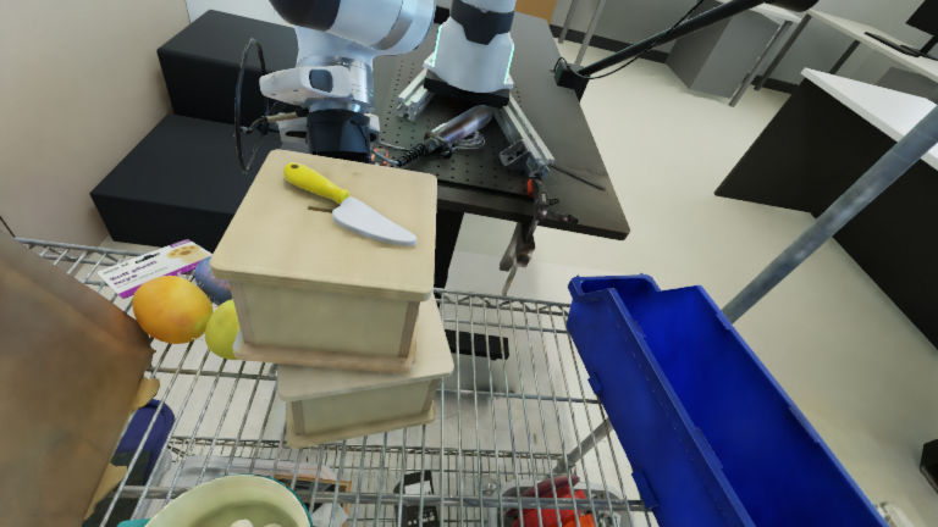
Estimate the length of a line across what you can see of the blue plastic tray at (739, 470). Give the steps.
Actual size ~ 18.0 cm
Edges: (632, 477), (770, 372)
Size in pixels = sqrt((770 - 632)**2 + (477 - 372)**2) = 173 px
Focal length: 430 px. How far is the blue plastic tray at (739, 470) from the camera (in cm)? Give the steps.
Distance = focal length * actual size / size in pixels = 430 * 18.0 / 173 = 44.7 cm
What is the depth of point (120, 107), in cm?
137.2
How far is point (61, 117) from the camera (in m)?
1.144
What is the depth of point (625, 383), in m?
0.471
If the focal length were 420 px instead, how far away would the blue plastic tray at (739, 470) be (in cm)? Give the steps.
Distance = focal length * actual size / size in pixels = 420 * 18.0 / 173 = 43.7 cm
